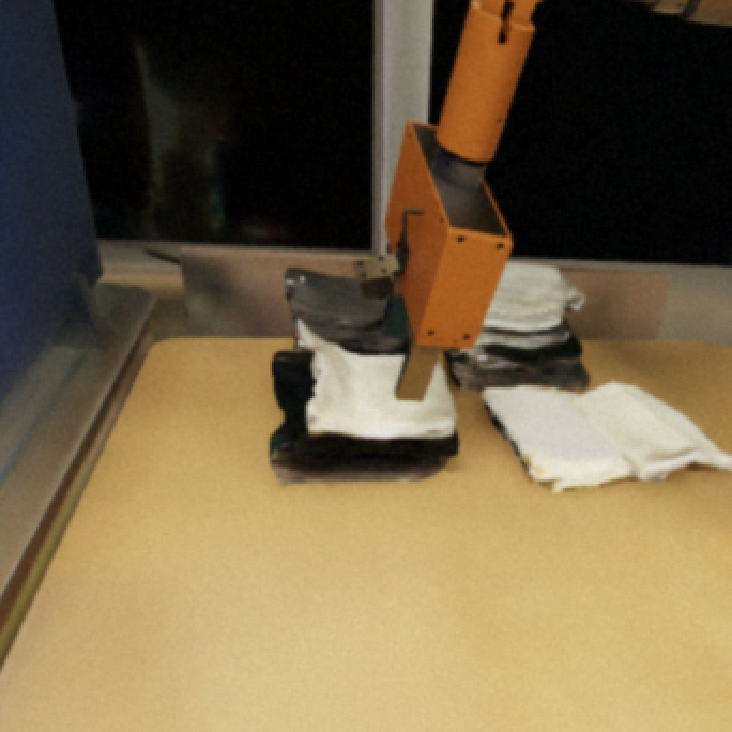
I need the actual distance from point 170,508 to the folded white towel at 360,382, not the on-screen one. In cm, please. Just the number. 20.9
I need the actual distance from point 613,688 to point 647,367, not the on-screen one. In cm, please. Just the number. 65.6
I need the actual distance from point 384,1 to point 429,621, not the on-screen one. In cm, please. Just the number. 116.0
